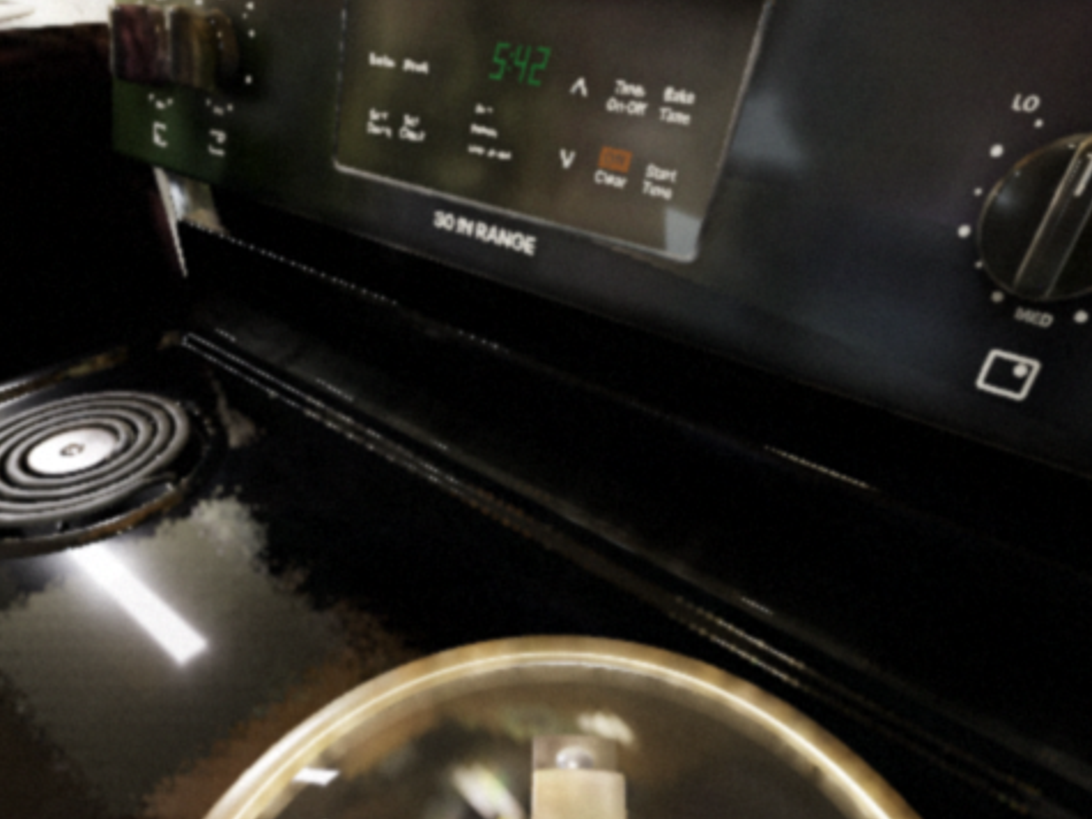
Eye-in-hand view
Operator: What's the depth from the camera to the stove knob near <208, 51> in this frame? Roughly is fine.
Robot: 45 centimetres
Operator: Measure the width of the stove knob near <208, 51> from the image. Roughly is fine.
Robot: 4 centimetres
